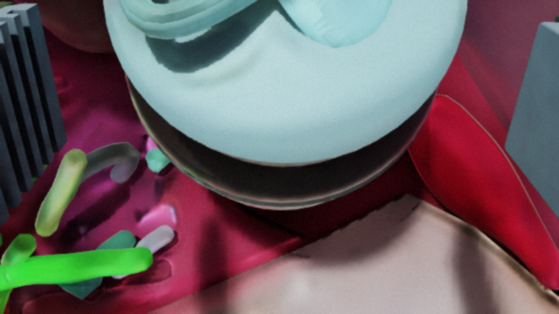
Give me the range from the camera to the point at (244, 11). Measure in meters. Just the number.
0.088
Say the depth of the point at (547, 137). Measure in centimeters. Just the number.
7.5
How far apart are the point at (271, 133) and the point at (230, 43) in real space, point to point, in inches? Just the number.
0.7
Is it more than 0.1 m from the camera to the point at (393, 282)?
yes
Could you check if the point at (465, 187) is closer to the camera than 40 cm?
yes
